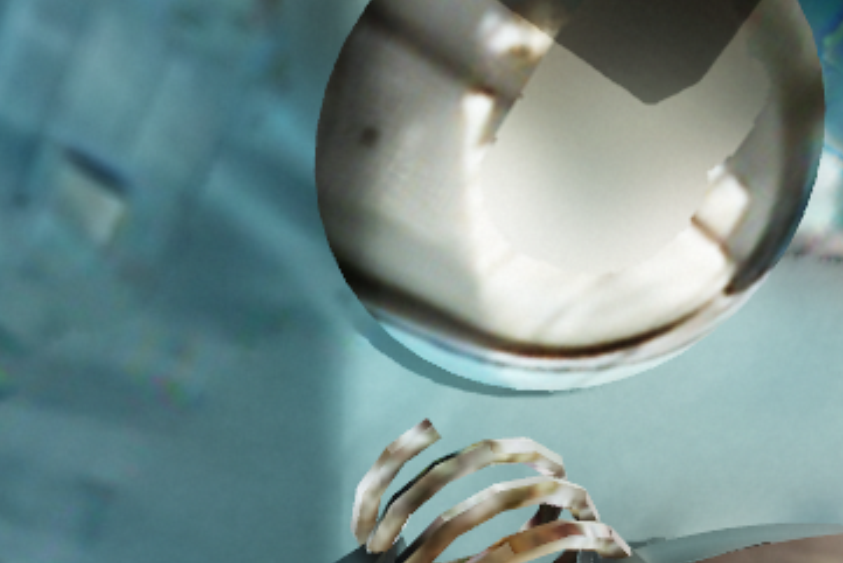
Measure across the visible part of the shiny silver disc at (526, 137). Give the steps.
Real span ≈ 6.7 cm
Edges: (315, 137), (824, 137)
Span in pixels = 824 − 315 = 509 px
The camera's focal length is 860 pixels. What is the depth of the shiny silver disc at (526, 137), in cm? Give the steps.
Distance from the camera = focal length × real span / span in pixels = 860 × 6.7 / 509 = 11.3 cm
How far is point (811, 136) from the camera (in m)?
0.116
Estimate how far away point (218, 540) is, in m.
0.137
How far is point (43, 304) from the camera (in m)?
0.112
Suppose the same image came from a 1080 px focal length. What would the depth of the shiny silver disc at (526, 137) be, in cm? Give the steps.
Distance from the camera = focal length × real span / span in pixels = 1080 × 6.7 / 509 = 14.2 cm
